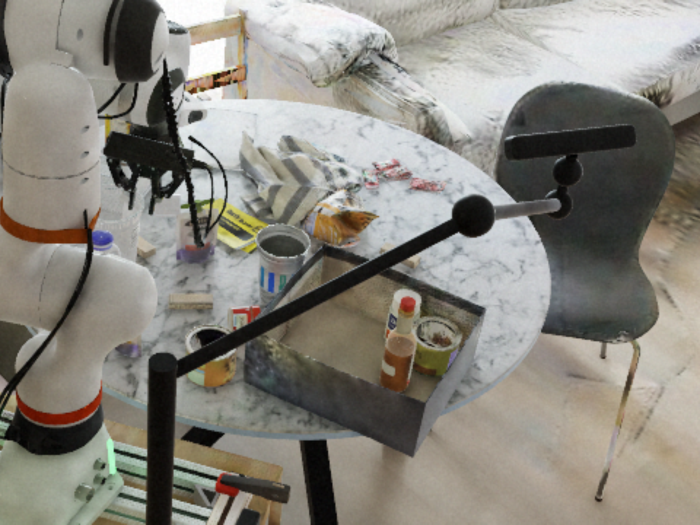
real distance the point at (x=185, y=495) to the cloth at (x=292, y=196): 2 feet.
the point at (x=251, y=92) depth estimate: 12 feet.
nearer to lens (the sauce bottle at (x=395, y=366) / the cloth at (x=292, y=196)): The sauce bottle.
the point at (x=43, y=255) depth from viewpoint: 4 feet.
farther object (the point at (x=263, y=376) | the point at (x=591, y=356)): The point at (x=591, y=356).
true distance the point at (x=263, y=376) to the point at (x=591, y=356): 5 feet.
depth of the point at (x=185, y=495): 5 feet.
